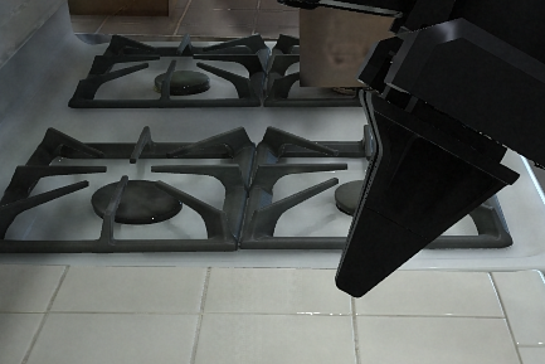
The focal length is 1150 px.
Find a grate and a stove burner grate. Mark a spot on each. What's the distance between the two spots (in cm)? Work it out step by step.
Grate: at (232, 147), depth ~ 118.1 cm
Stove burner grate: at (262, 179), depth ~ 108.4 cm
Gap in the image plane ~ 4.7 cm
Depth gap = 118.1 - 108.4 = 9.7 cm
Straight-line distance = sqrt(gap in the image plane**2 + depth gap**2) = sqrt(4.7**2 + 9.7**2) = 10.8 cm
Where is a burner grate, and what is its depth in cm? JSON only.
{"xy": [283, 86], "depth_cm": 136.6}
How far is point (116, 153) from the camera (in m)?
1.194
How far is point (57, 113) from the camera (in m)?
1.327
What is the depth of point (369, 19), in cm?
130.5
